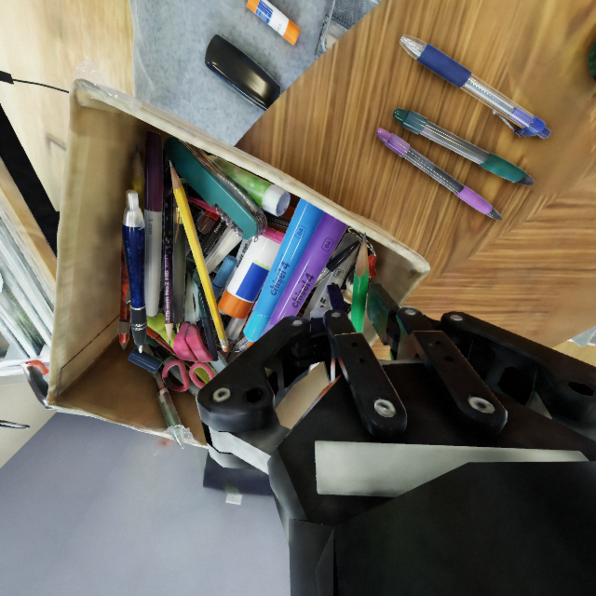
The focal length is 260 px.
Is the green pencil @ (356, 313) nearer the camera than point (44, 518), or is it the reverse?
The green pencil @ (356, 313) is closer.
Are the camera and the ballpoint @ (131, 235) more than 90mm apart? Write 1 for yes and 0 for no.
1
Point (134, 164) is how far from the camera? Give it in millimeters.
That's 165mm.
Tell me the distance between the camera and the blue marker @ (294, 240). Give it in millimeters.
Depth: 177mm.
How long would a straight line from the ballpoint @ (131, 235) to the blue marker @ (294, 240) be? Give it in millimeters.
Best guess: 110mm.
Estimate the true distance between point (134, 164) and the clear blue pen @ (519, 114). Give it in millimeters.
Close to 279mm.
